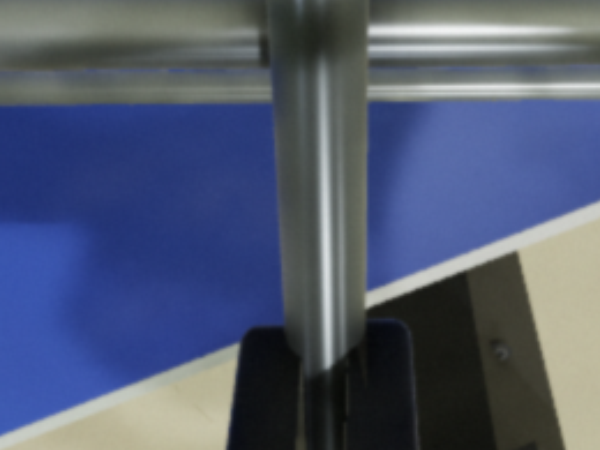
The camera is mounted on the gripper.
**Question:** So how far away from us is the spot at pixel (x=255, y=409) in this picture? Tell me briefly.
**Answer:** I'd estimate 97 mm.

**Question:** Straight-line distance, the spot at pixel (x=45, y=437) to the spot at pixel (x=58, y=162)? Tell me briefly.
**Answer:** roughly 1367 mm

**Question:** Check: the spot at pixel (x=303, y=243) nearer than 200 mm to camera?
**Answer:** Yes

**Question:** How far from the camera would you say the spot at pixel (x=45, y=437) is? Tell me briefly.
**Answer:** I'd say 1728 mm.

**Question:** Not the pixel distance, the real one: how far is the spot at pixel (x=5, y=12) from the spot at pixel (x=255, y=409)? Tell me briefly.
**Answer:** Best guess: 44 mm.

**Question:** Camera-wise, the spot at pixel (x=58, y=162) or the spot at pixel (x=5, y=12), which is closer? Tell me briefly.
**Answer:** The spot at pixel (x=5, y=12) is closer.

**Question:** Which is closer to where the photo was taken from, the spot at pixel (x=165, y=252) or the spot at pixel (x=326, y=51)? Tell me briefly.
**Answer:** The spot at pixel (x=326, y=51) is closer to the camera.

